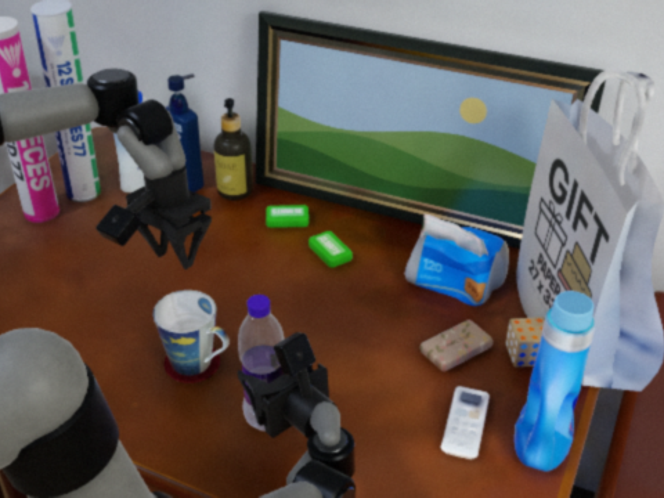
Measured across, the white mug at column 191, row 349 comes to 9 centimetres.
Between the white mug at column 191, row 349 and the white pink shuttlecock tube at column 31, row 158, the more distant from the lens is the white pink shuttlecock tube.
The width across the white remote control at column 473, row 403 works out to 5 centimetres.
The longest measurement of the white mug at column 191, row 349 is around 12 centimetres.
The distance between the lens and the white remote control at column 473, row 403 is 128 centimetres.
